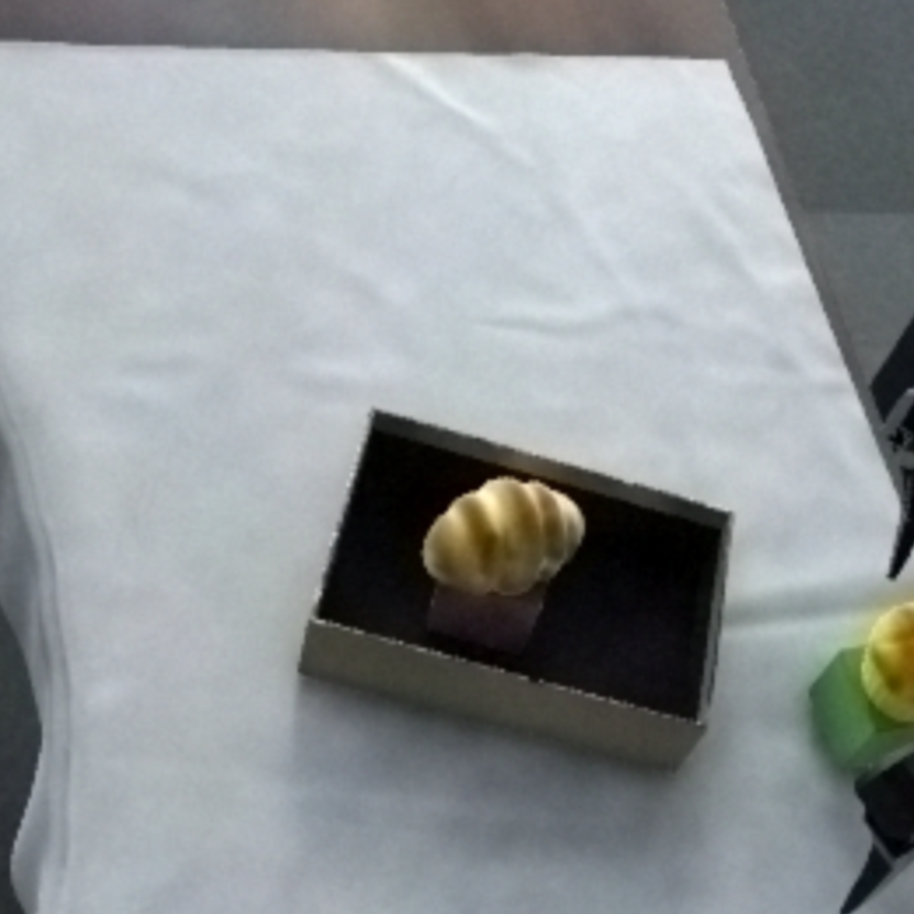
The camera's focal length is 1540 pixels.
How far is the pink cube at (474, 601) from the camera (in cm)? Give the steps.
Real size ≈ 6.2 cm
Edge pixels: (434, 592), (535, 617)
Size in pixels = sqrt((535 - 434)^2 + (617 - 592)^2) = 104 px
Depth = focal length * real size / size in pixels = 1540 * 6.2 / 104 = 91.8 cm
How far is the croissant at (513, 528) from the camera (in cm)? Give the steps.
Real size ≈ 7.9 cm
Edge pixels: (455, 588), (552, 490)
Size in pixels = sqrt((552 - 455)^2 + (588 - 490)^2) = 138 px
Depth = focal length * real size / size in pixels = 1540 * 7.9 / 138 = 88.2 cm
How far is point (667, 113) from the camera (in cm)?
122.6
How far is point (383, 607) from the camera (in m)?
0.950
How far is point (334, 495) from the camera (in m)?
0.983
